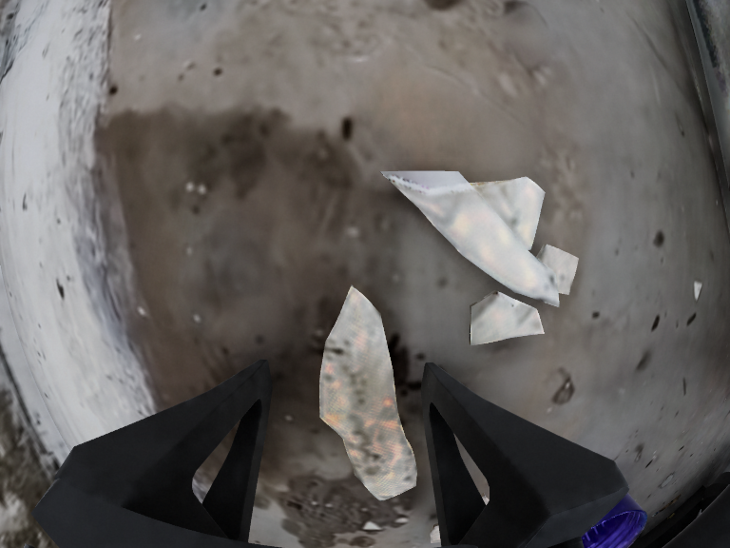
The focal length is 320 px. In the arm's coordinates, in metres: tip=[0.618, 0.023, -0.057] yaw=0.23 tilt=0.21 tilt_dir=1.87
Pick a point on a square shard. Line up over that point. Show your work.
Square shard: pixel (566, 272)
Going straight down, the gripper lands at: (346, 371)
Offset right in the image ~ 0.081 m
Offset up in the image ~ 0.039 m
Image right, in the arm's axes = (cos(yaw), sin(yaw)) = (cos(0.23), sin(0.23)) = (0.974, 0.228)
Image up, in the arm's axes = (-sin(yaw), cos(yaw)) = (-0.228, 0.974)
Move = offset right * image right + offset up * image up = 0.081 * (0.974, 0.228) + 0.039 * (-0.228, 0.974) = (0.070, 0.056) m
New position = tip + move = (0.618, 0.023) + (0.070, 0.056) = (0.688, 0.079) m
Distance to move = sqrt(0.070**2 + 0.056**2) = 0.090 m
Lined up before moving (within 0.02 m)? 0.090 >= 0.02, so no
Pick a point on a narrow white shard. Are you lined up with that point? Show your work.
Narrow white shard: pixel (524, 271)
Going straight down, the gripper lands at: (346, 371)
Offset right in the image ~ 0.061 m
Offset up in the image ~ 0.039 m
Image right, in the arm's axes = (cos(yaw), sin(yaw)) = (cos(0.23), sin(0.23)) = (0.974, 0.228)
Image up, in the arm's axes = (-sin(yaw), cos(yaw)) = (-0.228, 0.974)
Move = offset right * image right + offset up * image up = 0.061 * (0.974, 0.228) + 0.039 * (-0.228, 0.974) = (0.051, 0.052) m
New position = tip + move = (0.618, 0.023) + (0.051, 0.052) = (0.669, 0.075) m
Distance to move = sqrt(0.051**2 + 0.052**2) = 0.073 m
Lined up (within 0.02 m)? 0.073 >= 0.02, so no
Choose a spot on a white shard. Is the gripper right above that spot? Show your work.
White shard: pixel (523, 197)
Going straight down, the gripper lands at: (346, 371)
Offset right in the image ~ 0.059 m
Offset up in the image ~ 0.064 m
Image right, in the arm's axes = (cos(yaw), sin(yaw)) = (cos(0.23), sin(0.23)) = (0.974, 0.228)
Image up, in the arm's axes = (-sin(yaw), cos(yaw)) = (-0.228, 0.974)
Move = offset right * image right + offset up * image up = 0.059 * (0.974, 0.228) + 0.064 * (-0.228, 0.974) = (0.043, 0.076) m
New position = tip + move = (0.618, 0.023) + (0.043, 0.076) = (0.661, 0.099) m
Distance to move = sqrt(0.043**2 + 0.076**2) = 0.087 m
Lined up (within 0.02 m)? 0.087 >= 0.02, so no
